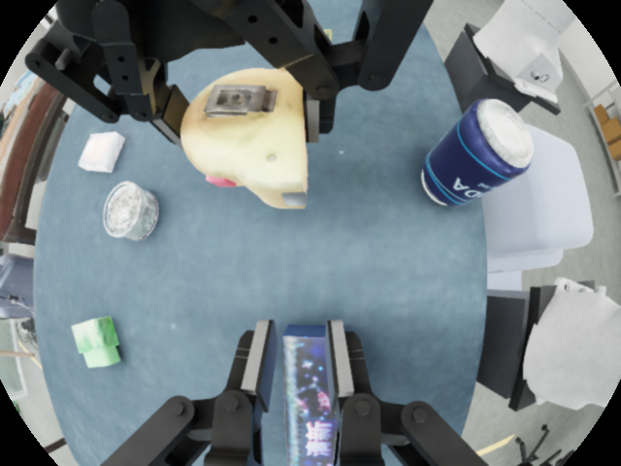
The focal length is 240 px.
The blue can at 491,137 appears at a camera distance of 11.3cm.
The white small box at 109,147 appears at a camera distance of 21.7cm.
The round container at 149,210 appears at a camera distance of 20.8cm.
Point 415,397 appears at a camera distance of 18.8cm.
